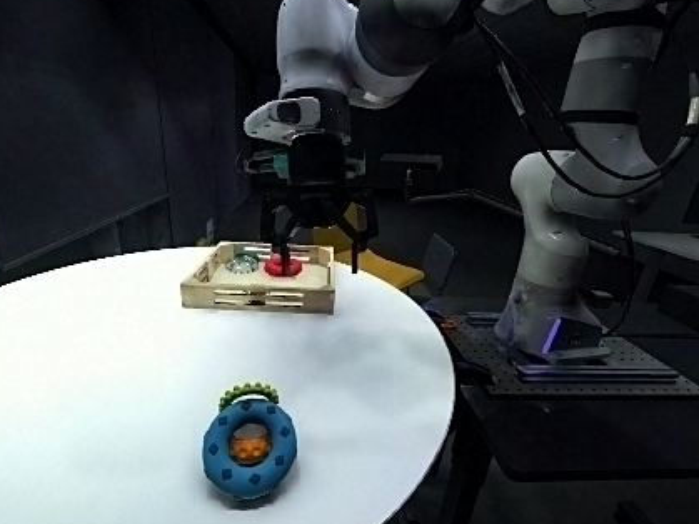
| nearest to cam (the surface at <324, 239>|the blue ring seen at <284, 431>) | The blue ring seen at <284, 431> |
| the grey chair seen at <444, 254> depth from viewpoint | 2238 millimeters |
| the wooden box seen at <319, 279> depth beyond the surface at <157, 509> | 548 millimeters |
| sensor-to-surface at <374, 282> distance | 881 millimeters |
